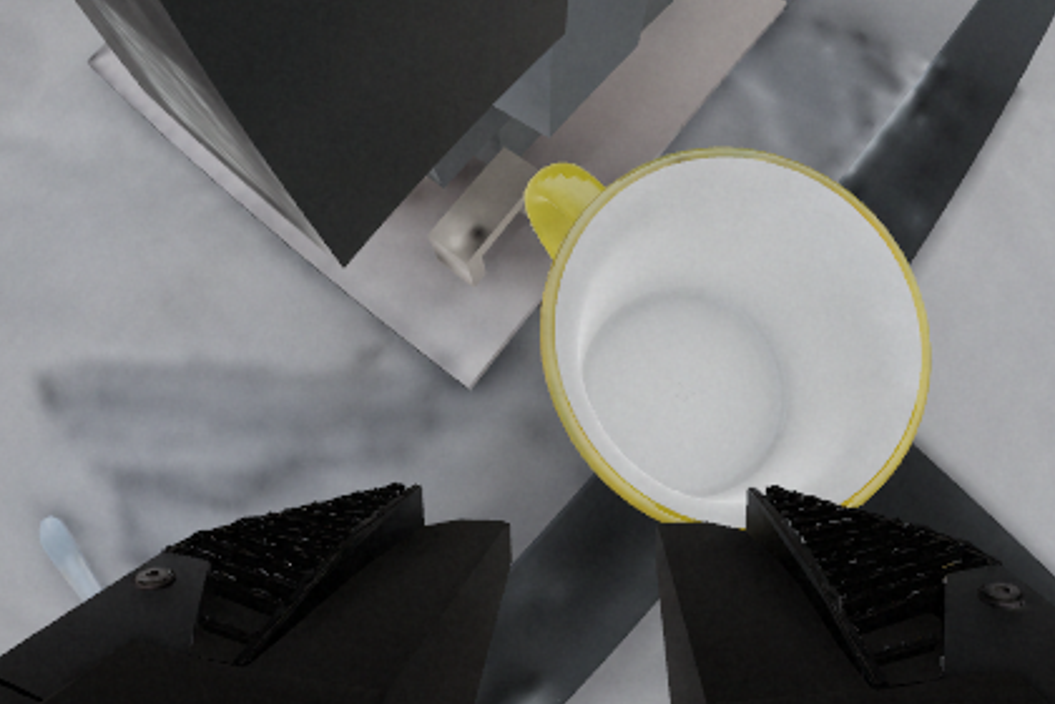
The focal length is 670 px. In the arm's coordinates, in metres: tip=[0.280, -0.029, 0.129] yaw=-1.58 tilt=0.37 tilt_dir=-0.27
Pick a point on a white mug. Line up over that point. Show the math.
White mug: pixel (681, 353)
Going straight down, the gripper lands at: (565, 529)
Error right in the picture ≈ 0.041 m
Error up in the picture ≈ 0.064 m
Picture right, in the arm's axes = (cos(yaw), sin(yaw)) = (cos(-1.58), sin(-1.58)) = (-0.009, -1.000)
Picture up, in the arm's axes = (-sin(yaw), cos(yaw)) = (1.000, -0.009)
Move = error right · picture right + error up · picture up = 0.041 · (-0.009, -1.000) + 0.064 · (1.000, -0.009) = (0.064, -0.042) m
Goal = tip + move = (0.280, -0.029) + (0.064, -0.042) = (0.344, -0.071) m
Distance to move = √(0.064² + (-0.042)²) = 0.077 m
Already lined up (within 0.02 m)? 0.077 ≥ 0.02, so no
